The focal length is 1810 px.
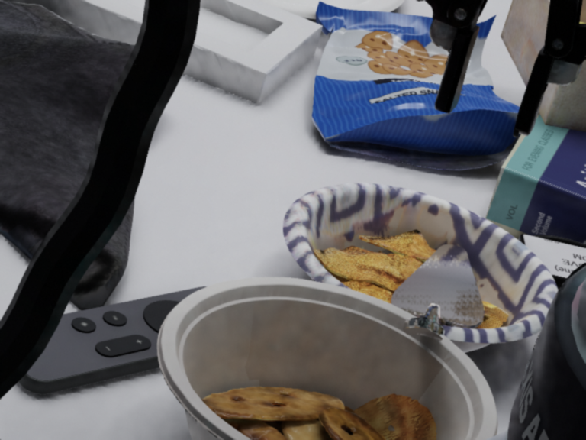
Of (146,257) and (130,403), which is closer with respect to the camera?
(130,403)

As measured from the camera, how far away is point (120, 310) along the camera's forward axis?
0.894 metres

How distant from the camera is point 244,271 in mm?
976

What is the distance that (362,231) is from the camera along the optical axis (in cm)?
101.0

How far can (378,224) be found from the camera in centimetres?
101.5

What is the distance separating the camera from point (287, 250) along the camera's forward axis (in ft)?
3.306

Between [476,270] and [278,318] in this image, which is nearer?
[278,318]

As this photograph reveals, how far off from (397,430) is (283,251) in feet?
0.610

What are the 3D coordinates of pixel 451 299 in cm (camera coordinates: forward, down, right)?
(94.6, 4.1, 8.3)

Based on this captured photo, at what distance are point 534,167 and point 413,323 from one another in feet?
1.001

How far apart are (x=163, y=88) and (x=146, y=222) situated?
0.608 metres

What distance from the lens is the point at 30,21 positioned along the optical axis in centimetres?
114.7

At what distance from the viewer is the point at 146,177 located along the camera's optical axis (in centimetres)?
103.9

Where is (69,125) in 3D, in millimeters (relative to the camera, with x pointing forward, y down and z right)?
(1039, -54, -128)

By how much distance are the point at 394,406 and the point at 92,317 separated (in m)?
0.154

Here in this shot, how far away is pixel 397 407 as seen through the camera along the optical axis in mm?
852

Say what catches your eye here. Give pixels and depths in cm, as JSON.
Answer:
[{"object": "brown snack", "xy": [247, 400], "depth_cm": 83.1}, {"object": "silver metal utensil", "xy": [457, 289], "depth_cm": 96.1}]
